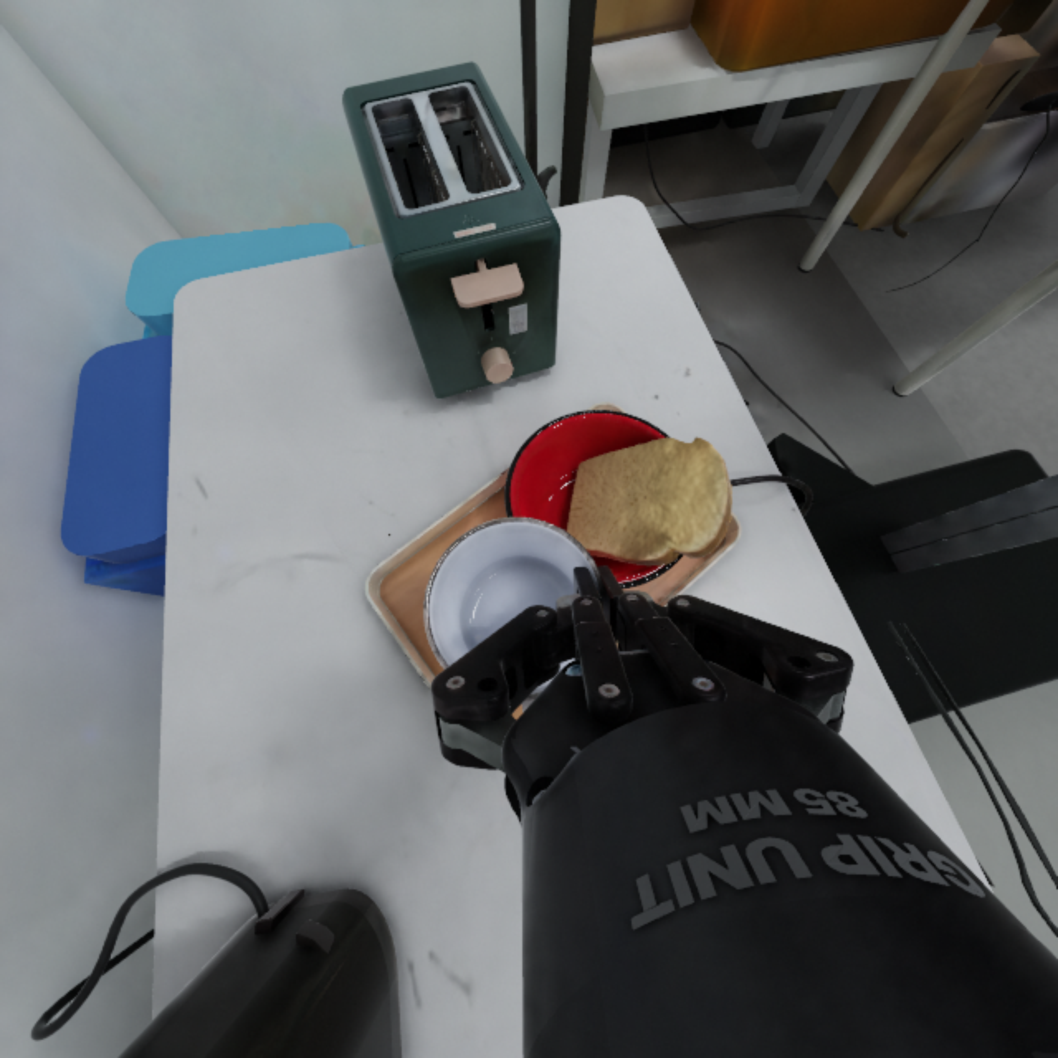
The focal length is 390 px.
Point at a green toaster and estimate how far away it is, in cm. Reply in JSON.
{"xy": [419, 161], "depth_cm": 36.5}
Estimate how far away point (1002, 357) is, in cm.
106.5
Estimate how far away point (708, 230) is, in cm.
123.3
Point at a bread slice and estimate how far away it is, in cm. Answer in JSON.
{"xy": [645, 483], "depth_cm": 31.6}
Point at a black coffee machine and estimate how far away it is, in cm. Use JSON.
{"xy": [275, 962], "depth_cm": 22.6}
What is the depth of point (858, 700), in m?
0.33
